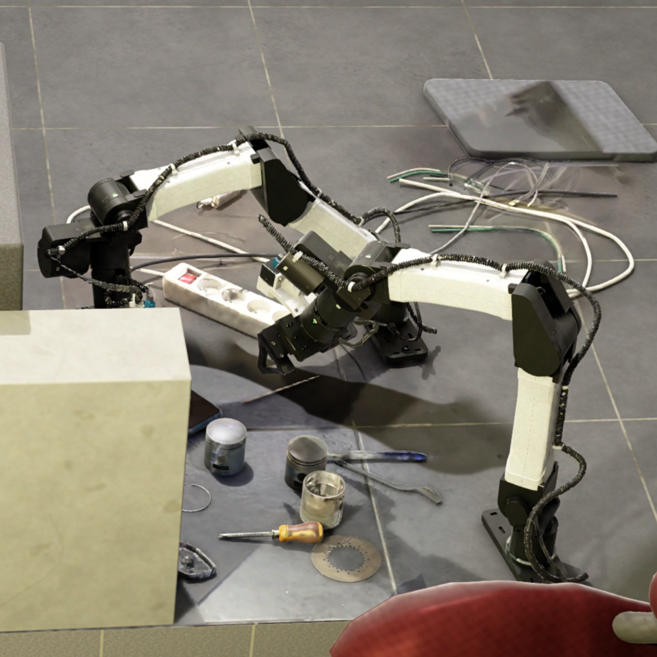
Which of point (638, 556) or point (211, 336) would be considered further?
point (211, 336)

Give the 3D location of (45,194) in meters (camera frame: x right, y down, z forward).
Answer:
(-0.463, -0.219, 4.213)

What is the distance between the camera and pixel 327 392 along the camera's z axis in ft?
12.677

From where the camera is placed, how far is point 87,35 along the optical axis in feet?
15.163

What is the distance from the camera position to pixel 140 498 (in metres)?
3.292

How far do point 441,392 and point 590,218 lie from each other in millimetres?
563

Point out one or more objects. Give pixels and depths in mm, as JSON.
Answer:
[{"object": "metal motorcycle piston", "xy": [310, 460], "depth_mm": 3642}, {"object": "grey metal piston", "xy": [231, 439], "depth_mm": 3660}, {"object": "white power strip", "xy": [200, 287], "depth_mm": 4009}, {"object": "grey rectangular slab", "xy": [547, 106], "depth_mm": 4532}, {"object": "toothed metal disc", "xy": [372, 569], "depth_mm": 3558}]

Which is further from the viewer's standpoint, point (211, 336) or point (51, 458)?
point (211, 336)

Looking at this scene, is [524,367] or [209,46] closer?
[524,367]

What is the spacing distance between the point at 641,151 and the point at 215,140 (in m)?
0.734

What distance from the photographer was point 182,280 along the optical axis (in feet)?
13.133

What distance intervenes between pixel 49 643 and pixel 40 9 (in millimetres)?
1612

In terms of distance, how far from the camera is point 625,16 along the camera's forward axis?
485.1 centimetres

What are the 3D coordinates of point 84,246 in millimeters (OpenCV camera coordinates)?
(-345, -115, 3633)

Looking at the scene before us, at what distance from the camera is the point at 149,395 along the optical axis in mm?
3191

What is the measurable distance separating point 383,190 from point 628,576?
38.39 inches

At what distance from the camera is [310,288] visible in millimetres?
3459

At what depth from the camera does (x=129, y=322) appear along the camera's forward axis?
326.6 cm
